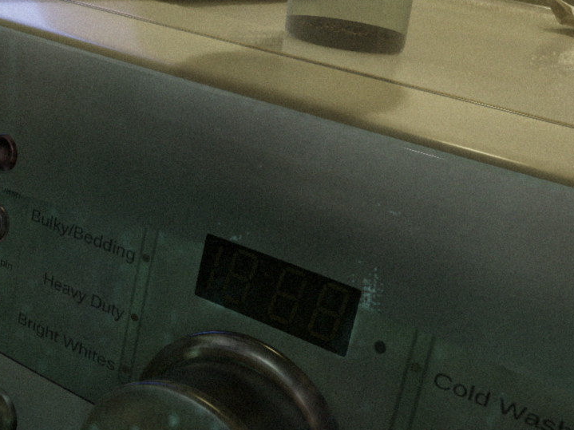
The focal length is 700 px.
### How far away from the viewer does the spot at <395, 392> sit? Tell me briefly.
142 millimeters from the camera.

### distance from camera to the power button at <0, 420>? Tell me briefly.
Somewhere near 203 millimeters.

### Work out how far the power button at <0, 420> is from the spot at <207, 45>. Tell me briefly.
Close to 119 millimeters.

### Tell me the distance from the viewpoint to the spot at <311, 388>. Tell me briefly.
149 millimeters, roughly.

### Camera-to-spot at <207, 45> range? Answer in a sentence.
The depth is 193 millimeters.

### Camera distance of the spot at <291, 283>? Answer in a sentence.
Its depth is about 152 millimeters.

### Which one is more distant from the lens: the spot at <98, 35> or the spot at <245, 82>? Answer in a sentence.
The spot at <98, 35> is further away.

